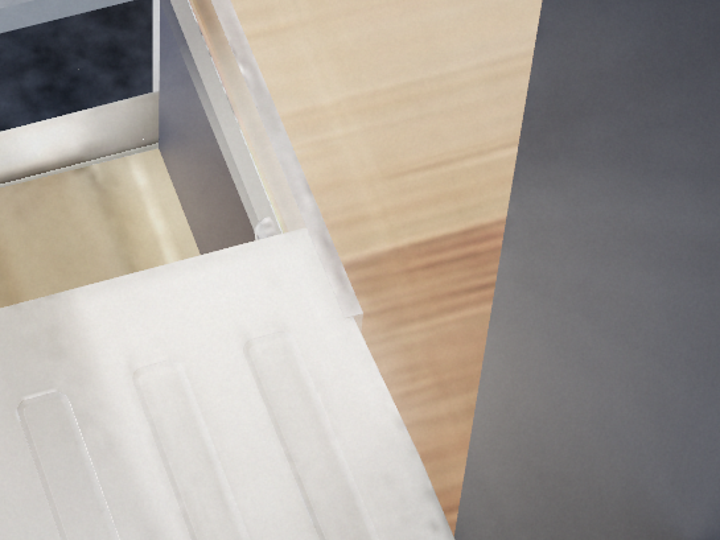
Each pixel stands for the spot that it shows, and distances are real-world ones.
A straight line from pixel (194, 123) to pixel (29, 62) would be 2 ft long.
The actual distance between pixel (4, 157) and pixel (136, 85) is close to 2 ft.
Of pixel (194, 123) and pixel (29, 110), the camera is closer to pixel (194, 123).
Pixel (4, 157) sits 2 ft from the camera.
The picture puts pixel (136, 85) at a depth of 4 ft.
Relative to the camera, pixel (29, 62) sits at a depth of 4 ft.
